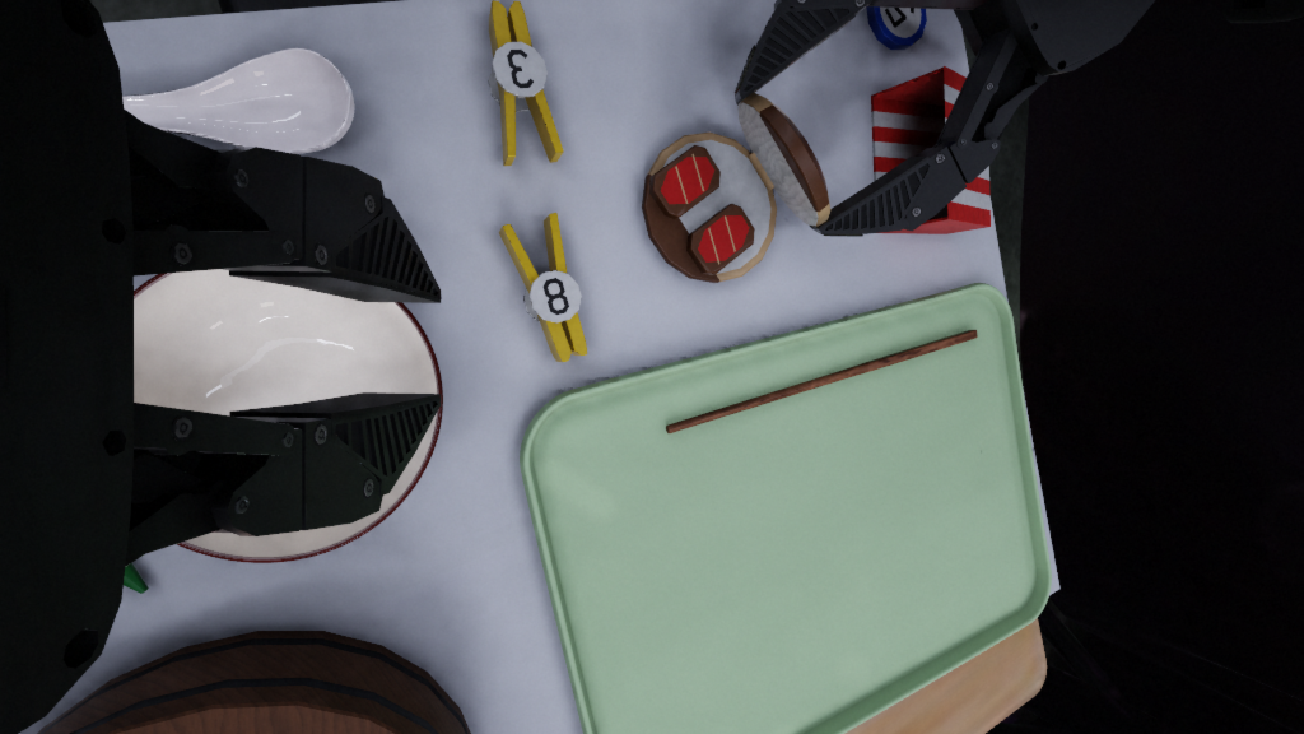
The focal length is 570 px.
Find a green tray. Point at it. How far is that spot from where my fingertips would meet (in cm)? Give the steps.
Where the fingertips would meet: at (402, 348), depth ≈ 20.0 cm
Green tray: at (838, 495), depth ≈ 38.1 cm
Forward = object depth − fingertip depth = 38.1 − 20.0 = 18.1 cm
Right of the fingertips ≈ 21.2 cm
Down from the fingertips ≈ 9.2 cm
Distance = √(forward² + right² + down²) = √(18.1² + 21.2² + 9.2²) = 29.4 cm
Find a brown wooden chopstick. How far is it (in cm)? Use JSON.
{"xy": [746, 405], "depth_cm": 34.7}
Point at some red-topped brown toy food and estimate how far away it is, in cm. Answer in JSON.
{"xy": [718, 231], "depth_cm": 32.8}
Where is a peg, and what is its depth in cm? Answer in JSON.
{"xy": [508, 88], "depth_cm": 27.9}
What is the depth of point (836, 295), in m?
0.380
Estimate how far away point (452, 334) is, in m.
0.292
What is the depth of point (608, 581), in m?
0.324
